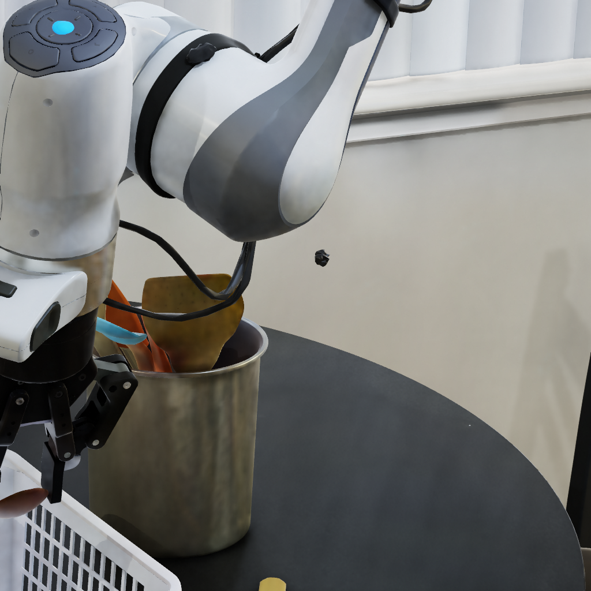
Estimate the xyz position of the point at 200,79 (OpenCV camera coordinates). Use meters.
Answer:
(-0.055, -0.125, 1.366)

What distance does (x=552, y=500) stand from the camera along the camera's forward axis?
6.367 feet

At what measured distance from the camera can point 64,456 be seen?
4.948 ft

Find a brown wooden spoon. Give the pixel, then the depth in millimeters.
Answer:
(17,507), 1520 millimeters

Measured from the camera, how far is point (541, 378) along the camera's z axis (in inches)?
110.54

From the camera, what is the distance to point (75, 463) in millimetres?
1524

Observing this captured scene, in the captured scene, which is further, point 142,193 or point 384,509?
point 142,193

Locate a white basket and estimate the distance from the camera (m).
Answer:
(97, 535), 1.612 m

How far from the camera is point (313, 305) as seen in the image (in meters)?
2.63

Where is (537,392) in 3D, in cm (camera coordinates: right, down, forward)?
(28.9, 11.6, 281.3)

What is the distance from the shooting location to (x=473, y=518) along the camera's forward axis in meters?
1.90

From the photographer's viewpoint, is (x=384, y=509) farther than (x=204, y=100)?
Yes

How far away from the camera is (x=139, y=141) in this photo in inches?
54.35

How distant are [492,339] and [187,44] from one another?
55.79 inches

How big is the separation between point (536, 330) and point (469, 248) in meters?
0.15

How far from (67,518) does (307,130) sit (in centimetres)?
42.0

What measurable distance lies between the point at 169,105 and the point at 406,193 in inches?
50.60

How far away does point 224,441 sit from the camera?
1.80m

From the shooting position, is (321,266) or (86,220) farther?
(321,266)
